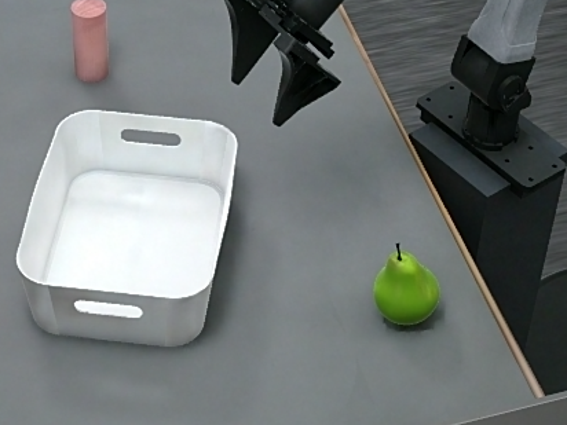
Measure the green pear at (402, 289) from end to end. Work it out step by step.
Physical span: about 7.1 cm
Edges: (381, 269), (429, 314)
Span in the image = sqrt((429 - 381)^2 + (314 - 269)^2) = 66 px
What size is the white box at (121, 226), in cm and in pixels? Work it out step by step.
Physical span: about 22.9 cm
Edges: (27, 214), (221, 239)
Span in the image = sqrt((221 - 27)^2 + (239 - 214)^2) = 196 px
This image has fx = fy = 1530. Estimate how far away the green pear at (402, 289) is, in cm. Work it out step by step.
Depth = focal length * physical span / span in the image = 1530 * 7.1 / 66 = 164.6 cm
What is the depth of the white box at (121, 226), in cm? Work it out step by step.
Depth = focal length * physical span / span in the image = 1530 * 22.9 / 196 = 178.8 cm
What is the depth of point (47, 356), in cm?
162.6
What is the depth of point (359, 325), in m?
1.67
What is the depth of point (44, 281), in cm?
170.3
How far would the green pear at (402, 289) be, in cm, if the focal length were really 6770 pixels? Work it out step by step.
Depth = focal length * physical span / span in the image = 6770 * 7.1 / 66 = 728.3 cm
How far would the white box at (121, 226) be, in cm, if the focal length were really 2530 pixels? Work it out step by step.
Depth = focal length * physical span / span in the image = 2530 * 22.9 / 196 = 295.6 cm
